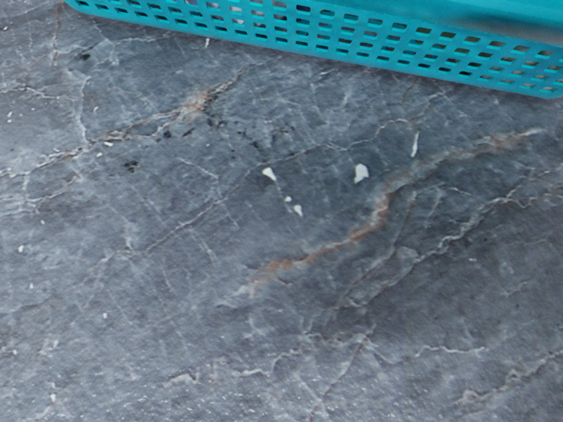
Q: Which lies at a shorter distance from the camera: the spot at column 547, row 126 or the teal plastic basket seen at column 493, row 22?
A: the teal plastic basket seen at column 493, row 22
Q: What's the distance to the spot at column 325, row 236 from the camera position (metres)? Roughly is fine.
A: 0.26 m
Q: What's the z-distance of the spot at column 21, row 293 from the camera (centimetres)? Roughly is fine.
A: 25 cm
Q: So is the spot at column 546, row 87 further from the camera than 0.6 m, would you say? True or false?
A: false
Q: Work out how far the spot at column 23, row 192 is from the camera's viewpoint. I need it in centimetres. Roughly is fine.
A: 26 cm
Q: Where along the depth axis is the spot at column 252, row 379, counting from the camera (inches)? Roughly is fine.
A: 9 in
